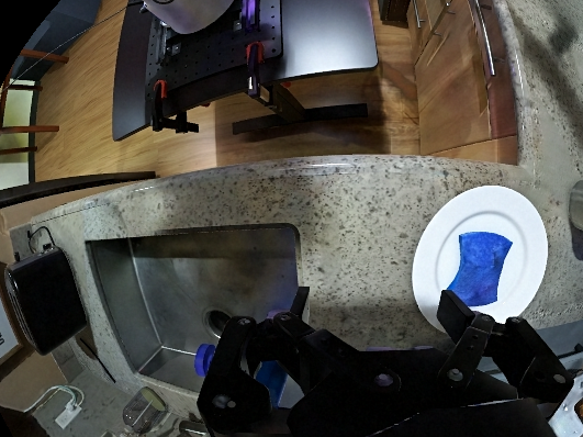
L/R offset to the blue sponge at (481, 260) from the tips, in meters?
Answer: Right: 0.164m
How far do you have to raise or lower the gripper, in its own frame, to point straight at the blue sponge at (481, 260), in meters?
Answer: Down: 0.017m
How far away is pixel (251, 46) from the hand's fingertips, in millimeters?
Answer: 415mm
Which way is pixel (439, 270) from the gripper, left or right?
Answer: Right
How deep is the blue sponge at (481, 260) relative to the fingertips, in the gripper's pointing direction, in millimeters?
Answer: 120mm
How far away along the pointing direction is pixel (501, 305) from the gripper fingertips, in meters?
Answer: 0.130m
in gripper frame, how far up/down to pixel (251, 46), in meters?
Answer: Up: 0.310m
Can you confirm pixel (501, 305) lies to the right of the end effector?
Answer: Yep
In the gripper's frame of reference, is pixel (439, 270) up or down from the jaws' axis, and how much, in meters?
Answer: Down: 0.038m
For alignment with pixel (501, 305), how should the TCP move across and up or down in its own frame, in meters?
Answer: Right: 0.227m / down: 0.092m
